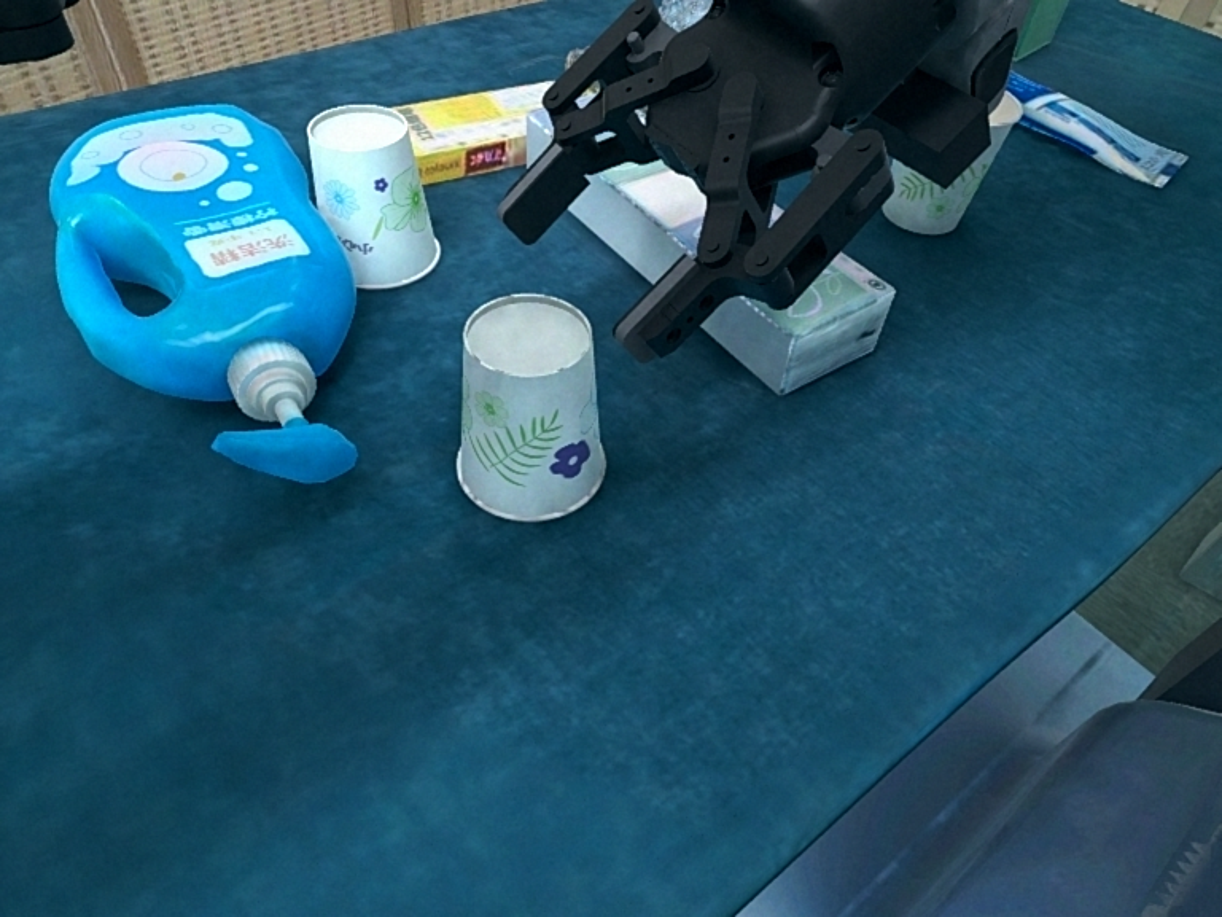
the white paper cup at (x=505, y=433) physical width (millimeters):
57
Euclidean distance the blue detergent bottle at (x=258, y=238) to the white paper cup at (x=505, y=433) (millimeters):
177
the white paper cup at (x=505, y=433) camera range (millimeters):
334
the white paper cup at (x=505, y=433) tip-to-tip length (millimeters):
102
